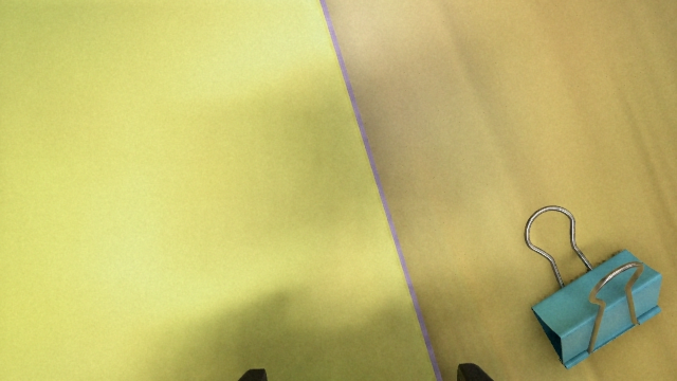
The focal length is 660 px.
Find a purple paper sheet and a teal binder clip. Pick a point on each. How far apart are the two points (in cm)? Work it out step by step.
Purple paper sheet: pixel (353, 104), depth ≈ 18.3 cm
Teal binder clip: pixel (625, 278), depth ≈ 18.3 cm
Offset in the image plane ≈ 8.9 cm
Depth offset = 18.3 - 18.3 = 0.0 cm
Distance = sqrt(offset in the image plane^2 + depth offset^2) = sqrt(8.9^2 + 0.0^2) = 8.9 cm
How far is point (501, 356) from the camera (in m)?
0.19
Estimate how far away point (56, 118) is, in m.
0.17
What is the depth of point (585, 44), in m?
0.19
